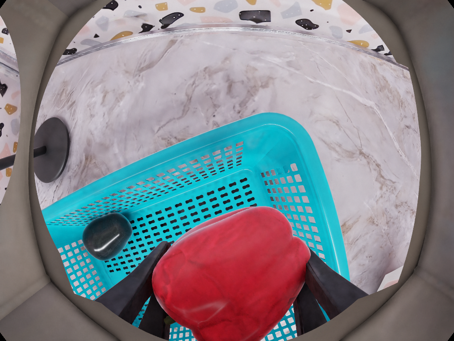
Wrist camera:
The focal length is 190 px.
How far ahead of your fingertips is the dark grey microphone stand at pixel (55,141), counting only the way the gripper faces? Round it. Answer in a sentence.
It's 6 inches.

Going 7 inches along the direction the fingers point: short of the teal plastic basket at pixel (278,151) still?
No

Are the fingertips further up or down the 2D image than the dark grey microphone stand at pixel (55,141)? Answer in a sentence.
In the 2D image, the fingertips appear further down.

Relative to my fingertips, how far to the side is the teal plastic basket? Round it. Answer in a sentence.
I'd say 2 inches to the right.

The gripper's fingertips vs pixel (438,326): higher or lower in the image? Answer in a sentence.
In the image, the gripper's fingertips appear higher than pixel (438,326).

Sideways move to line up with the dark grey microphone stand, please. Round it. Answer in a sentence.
It's 12 inches to the left.

